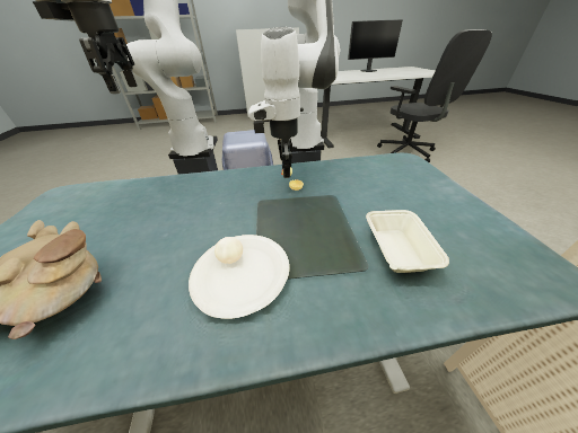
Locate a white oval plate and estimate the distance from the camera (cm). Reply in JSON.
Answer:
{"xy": [265, 270], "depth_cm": 48.9}

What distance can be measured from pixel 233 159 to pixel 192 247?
22.69 inches

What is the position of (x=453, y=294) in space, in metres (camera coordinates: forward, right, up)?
(0.437, 0.318, -0.152)

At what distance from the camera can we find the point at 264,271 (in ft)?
1.599

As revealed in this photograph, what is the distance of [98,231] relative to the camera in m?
0.613

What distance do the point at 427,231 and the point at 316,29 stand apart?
0.721m

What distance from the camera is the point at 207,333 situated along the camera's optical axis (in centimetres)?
39.4

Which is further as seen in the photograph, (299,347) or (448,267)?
(448,267)

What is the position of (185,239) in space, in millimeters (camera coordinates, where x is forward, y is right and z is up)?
(579, -265, -59)

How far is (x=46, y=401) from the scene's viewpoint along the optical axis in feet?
1.068

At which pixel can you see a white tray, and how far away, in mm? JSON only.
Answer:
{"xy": [410, 249], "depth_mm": 527}

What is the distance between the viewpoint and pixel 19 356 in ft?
1.226

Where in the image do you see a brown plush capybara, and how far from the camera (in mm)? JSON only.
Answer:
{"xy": [27, 292], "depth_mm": 372}

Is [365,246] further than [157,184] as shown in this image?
No

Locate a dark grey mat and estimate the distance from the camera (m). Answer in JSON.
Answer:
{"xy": [329, 247], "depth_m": 0.538}

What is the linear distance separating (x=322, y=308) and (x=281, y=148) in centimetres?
42.1

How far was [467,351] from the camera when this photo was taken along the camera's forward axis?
2.763 ft

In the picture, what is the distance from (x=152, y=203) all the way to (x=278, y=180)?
1.340ft

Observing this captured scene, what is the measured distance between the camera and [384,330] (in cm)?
38.8

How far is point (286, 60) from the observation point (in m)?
0.484

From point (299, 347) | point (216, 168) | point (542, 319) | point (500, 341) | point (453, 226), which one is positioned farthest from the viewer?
point (216, 168)
